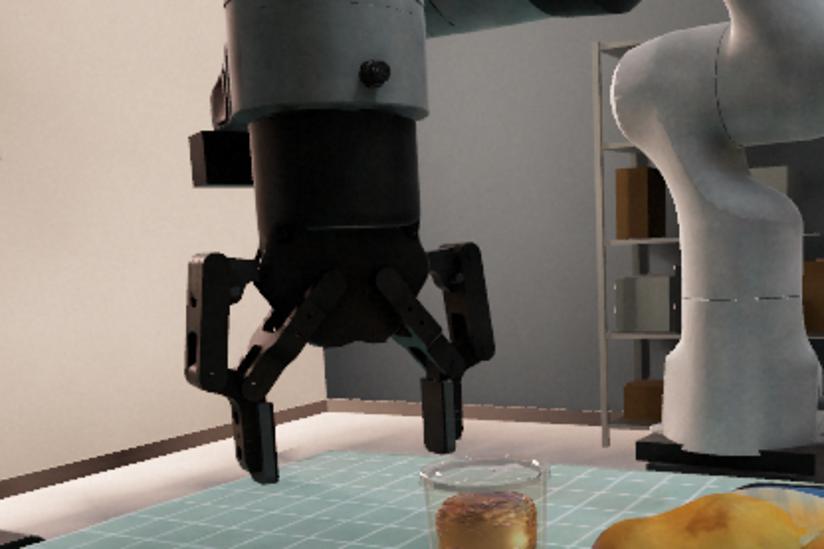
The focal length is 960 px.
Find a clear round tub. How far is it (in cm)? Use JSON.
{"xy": [506, 526], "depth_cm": 59.2}
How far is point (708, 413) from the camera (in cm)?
88.3
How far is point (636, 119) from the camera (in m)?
0.898
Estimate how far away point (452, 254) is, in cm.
47.6
